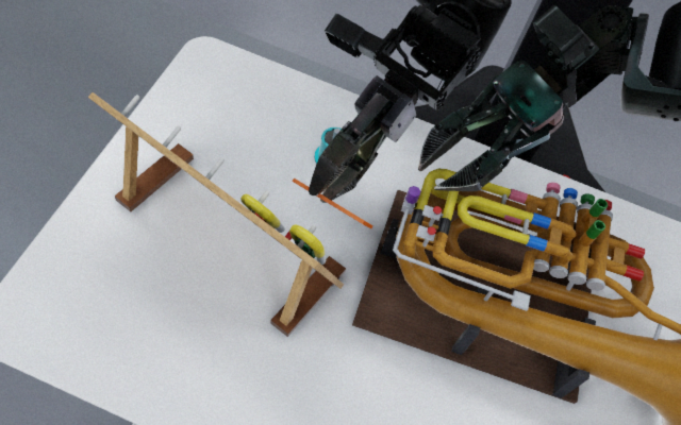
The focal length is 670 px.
Q1. Between pixel (149,329) and the wooden peg rack @ (134,193), what's the distance? Measure in cm. Answer in JSON.
A1. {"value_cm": 19.8}

Q2. Would you say pixel (30,11) lies more than 400 centimeters from where the camera is? Answer in JSON.
A2. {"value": false}

Q3. Of the two, pixel (367,6) and the euphonium @ (630,370), which one is farther back? Answer in JSON.
A3. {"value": "pixel (367,6)"}

Q4. Relative to the camera, is the wooden peg rack @ (134,193) farther off than the yellow u-shaped tube @ (261,210)? Answer in JSON.
A4. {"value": true}

Q5. Depth reading at pixel (502,30)? Measure in cm. Answer in JSON.
A5. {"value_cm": 237.4}

